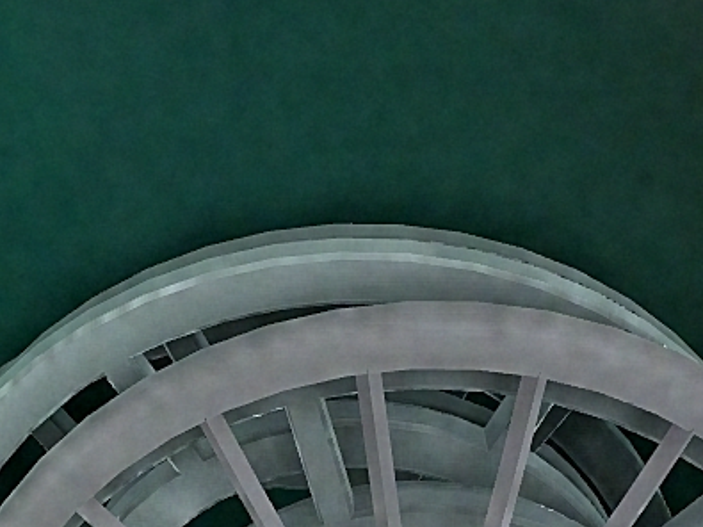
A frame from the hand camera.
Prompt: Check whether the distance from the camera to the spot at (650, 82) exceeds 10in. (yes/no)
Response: No.

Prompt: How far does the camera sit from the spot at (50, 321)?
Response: 4.5in.

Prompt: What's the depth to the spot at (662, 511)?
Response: 4.6in.

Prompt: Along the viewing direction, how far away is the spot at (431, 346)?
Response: 3.7in.

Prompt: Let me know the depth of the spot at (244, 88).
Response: 4.3in.

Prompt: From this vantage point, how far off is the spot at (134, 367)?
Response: 4.0in.

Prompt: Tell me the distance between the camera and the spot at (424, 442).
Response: 4.1in.

